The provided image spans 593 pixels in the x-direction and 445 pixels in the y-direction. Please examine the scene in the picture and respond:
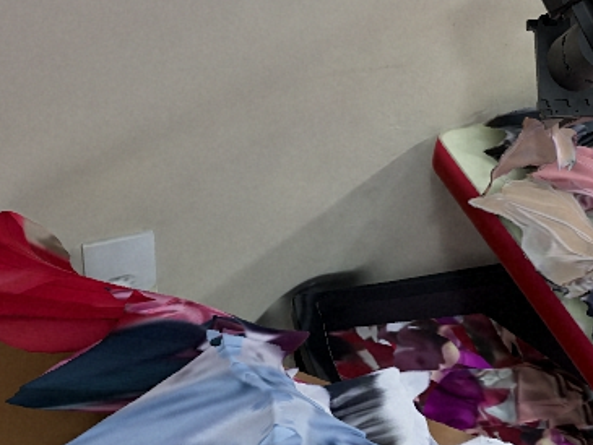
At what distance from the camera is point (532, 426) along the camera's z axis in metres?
1.382

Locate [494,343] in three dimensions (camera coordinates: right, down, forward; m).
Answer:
(0.250, 0.153, 1.511)

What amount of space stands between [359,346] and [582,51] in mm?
609

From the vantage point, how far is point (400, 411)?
102.3 cm

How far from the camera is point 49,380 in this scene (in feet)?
3.547

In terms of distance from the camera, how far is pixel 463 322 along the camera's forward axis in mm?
1546

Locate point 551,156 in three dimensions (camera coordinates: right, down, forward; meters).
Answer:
(0.277, -0.072, 1.301)

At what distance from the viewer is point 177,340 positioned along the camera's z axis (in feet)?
3.399

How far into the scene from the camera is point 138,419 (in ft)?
3.249

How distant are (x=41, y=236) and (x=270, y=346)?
0.357 metres

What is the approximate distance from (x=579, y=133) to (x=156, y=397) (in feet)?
2.137

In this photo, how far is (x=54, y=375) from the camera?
1.082m

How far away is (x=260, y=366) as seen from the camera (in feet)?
3.198

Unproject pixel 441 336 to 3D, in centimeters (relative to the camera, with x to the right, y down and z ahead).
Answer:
(18.4, 14.6, 152.9)

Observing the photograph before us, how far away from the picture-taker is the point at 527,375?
1460 mm

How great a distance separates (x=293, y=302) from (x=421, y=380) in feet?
1.514

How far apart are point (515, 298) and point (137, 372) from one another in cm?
72.4

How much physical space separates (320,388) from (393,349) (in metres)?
0.494
